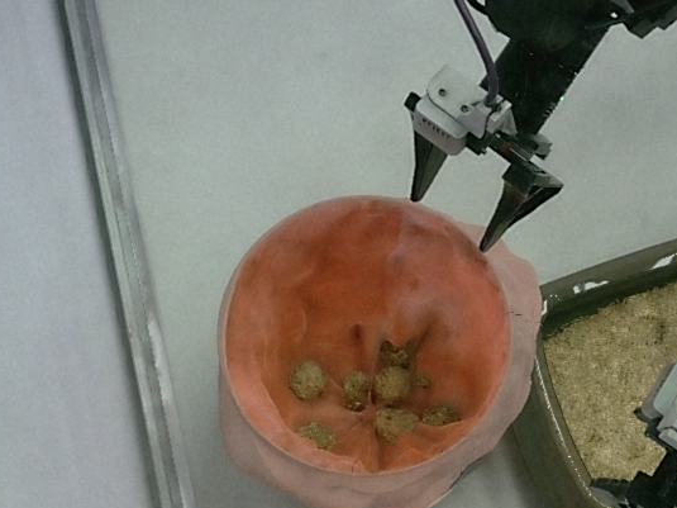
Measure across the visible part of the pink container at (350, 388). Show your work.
Physical span ≈ 26.5 cm
Opposite edges: (289, 496), (449, 214)
Span in the image = √((449 - 289)² + (496 - 214)²) = 324 px
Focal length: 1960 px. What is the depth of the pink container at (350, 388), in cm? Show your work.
Distance = focal length × physical span / span in the image = 1960 × 26.5 / 324 = 160.3 cm
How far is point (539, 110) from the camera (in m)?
1.453
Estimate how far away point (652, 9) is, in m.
1.404
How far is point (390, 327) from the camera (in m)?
1.762
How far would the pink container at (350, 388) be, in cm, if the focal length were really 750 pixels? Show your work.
Distance = focal length × physical span / span in the image = 750 × 26.5 / 324 = 61.3 cm
